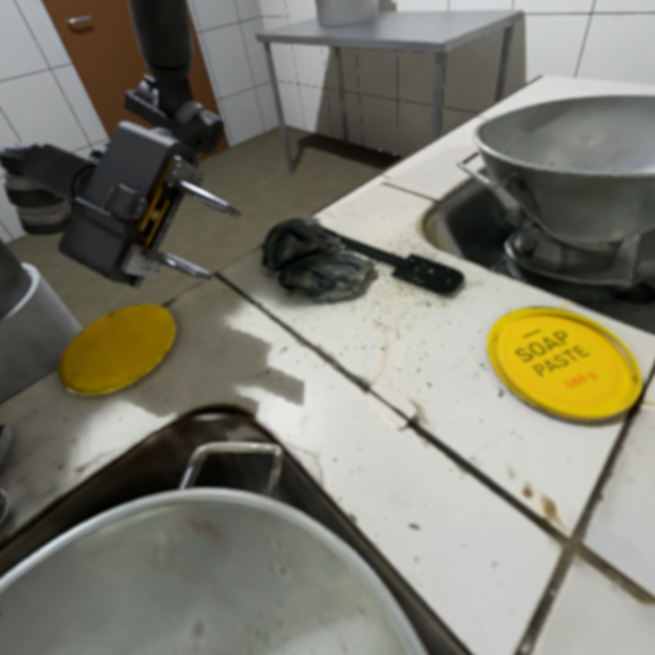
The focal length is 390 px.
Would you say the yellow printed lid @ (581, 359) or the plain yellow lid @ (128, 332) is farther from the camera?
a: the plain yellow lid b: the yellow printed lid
a: the plain yellow lid

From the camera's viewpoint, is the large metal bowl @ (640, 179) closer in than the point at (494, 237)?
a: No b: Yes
b: Yes

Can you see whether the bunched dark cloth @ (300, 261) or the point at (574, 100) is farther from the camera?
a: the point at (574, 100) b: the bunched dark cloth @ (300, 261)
a: the point at (574, 100)

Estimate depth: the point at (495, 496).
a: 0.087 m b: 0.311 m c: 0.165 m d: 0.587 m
b: 0.311 m

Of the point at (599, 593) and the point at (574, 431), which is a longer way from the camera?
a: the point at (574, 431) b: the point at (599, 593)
a: the point at (574, 431)

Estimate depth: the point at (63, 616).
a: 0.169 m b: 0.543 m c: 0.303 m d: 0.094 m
c: 0.303 m

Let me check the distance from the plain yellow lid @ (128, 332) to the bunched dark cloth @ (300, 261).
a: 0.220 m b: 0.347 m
a: 0.220 m

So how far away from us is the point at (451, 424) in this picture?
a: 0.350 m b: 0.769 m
a: 0.350 m

